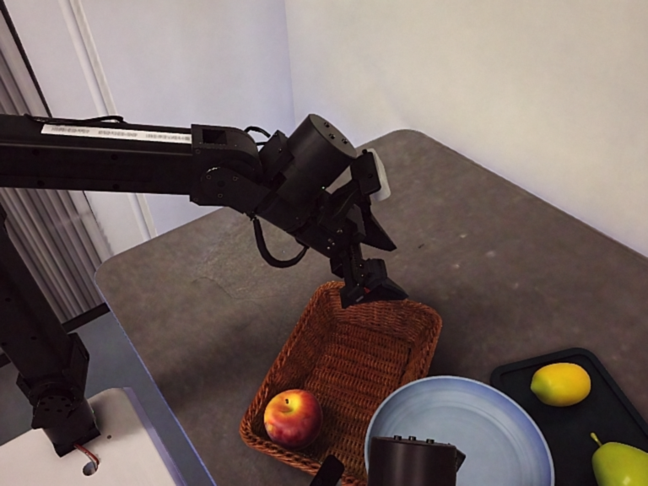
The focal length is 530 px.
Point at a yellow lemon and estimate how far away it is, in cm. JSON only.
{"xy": [561, 385], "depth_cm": 68.1}
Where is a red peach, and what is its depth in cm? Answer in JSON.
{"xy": [290, 413], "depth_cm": 64.6}
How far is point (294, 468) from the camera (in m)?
0.68
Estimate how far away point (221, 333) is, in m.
0.85
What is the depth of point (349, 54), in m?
1.38
